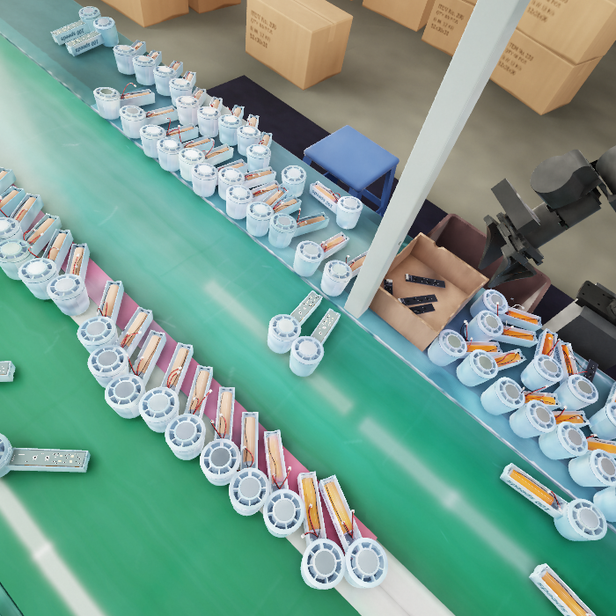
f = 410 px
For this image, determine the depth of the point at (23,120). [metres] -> 1.017 m
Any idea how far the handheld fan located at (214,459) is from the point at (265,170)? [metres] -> 0.702 m
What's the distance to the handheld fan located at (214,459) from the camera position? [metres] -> 0.606 m
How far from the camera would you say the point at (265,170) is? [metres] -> 1.024 m
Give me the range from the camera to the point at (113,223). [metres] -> 0.891 m
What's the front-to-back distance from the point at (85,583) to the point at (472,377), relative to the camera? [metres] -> 0.220 m
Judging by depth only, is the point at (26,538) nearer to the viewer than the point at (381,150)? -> Yes
